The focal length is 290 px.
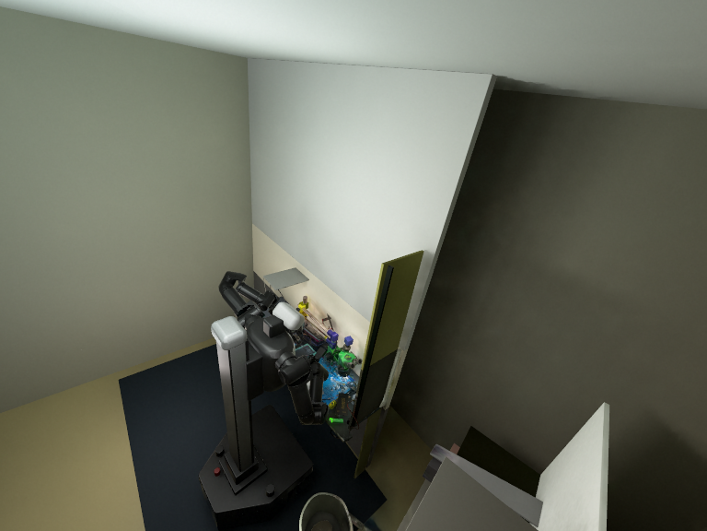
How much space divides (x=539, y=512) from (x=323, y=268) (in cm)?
167.4

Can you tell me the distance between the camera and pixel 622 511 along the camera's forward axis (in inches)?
57.83

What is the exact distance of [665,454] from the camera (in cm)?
129.2

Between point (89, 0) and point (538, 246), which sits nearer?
point (89, 0)

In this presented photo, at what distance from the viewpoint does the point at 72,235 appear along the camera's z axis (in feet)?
6.62

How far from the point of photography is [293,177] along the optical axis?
2.09m

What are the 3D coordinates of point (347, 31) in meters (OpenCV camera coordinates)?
(-0.015, -0.567, 0.712)

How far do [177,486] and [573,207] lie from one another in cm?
291.5

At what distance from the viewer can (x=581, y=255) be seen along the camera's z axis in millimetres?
1365

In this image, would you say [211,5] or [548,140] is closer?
[211,5]

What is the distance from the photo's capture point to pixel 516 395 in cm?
176.7

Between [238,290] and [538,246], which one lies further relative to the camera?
[238,290]

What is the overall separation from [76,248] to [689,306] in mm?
3396

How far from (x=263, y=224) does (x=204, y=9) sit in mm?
1979

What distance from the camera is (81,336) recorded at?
234.7 cm

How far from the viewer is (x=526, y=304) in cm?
160.6

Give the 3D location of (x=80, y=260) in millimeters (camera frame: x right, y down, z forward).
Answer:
(-1969, -37, 2113)
